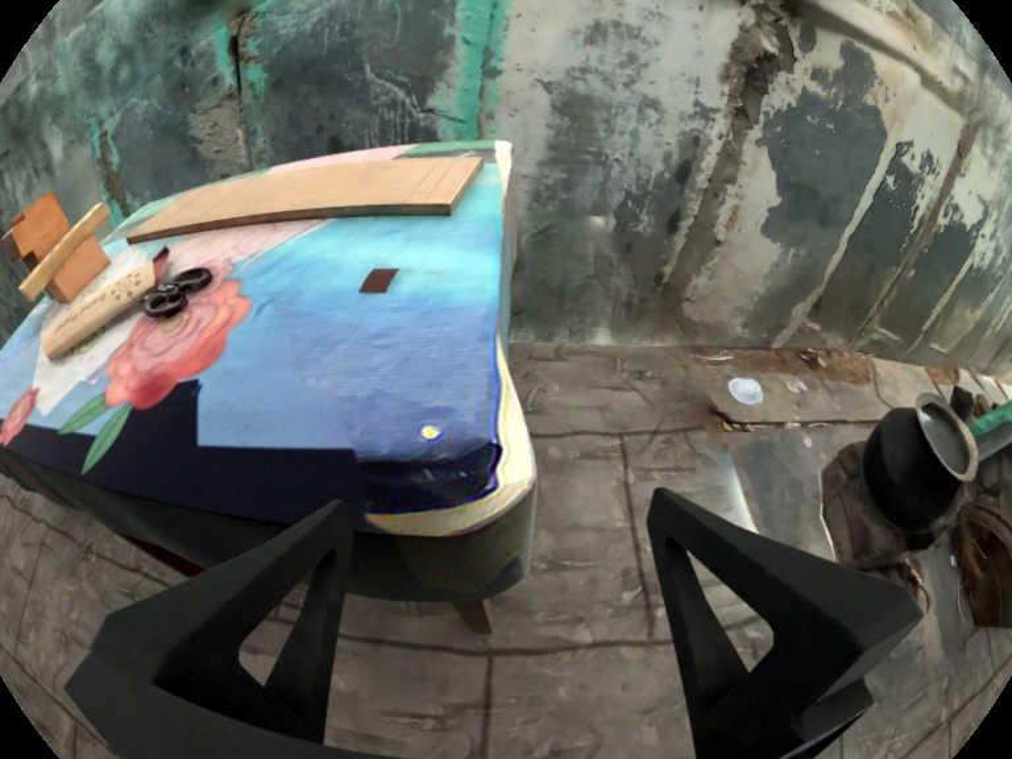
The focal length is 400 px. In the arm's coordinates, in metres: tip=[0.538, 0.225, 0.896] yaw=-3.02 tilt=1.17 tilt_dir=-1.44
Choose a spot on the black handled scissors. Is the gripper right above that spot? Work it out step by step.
Black handled scissors: at (173, 287)
Where the gripper would land: (507, 661)
Gap right in the image ≈ -0.349 m
Gap up in the image ≈ 0.257 m
Image right, in the arm's axes = (cos(yaw), sin(yaw)) = (cos(-3.02), sin(-3.02)) = (-0.993, -0.121)
Image up, in the arm's axes = (-sin(yaw), cos(yaw)) = (0.121, -0.993)
Move = gap right × image right + gap up × image up = -0.349 × (-0.993, -0.121) + 0.257 × (0.121, -0.993) = (0.378, -0.213) m
Goal = tip + move = (0.538, 0.225) + (0.378, -0.213) = (0.916, 0.012) m
Distance to move = √(0.378² + (-0.213)²) = 0.434 m
Lined up (within 0.02 m)? 0.434 ≥ 0.02, so no
